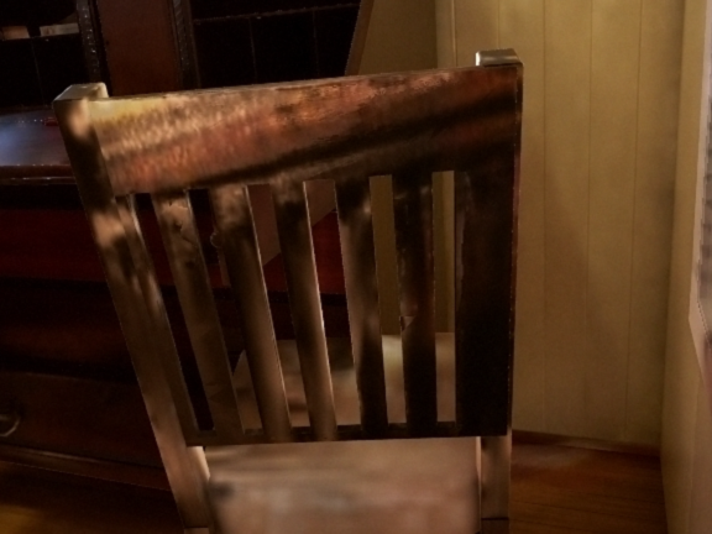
<question>Measure the straight-line distance from the chair at pixel (323,456) to point (549,487). [centimeters]</question>
<answer>Around 86.1 cm.</answer>
<question>Measure the straight-line distance from point (566,38) to point (668,343). [centimeters]</question>
<answer>Around 60.9 cm.</answer>
<question>Measure the straight-line distance from point (305,230) to point (283,309). [centimeters]</question>
<answer>Around 58.4 cm.</answer>
<question>Measure the straight-line distance from point (14,161) to point (144,202). [centimeters]</question>
<answer>Around 33.7 cm.</answer>
<question>How much distance separates the camera from the chair at pixel (323,456) (centimeters)?</question>
<answer>Roughly 74.8 cm.</answer>
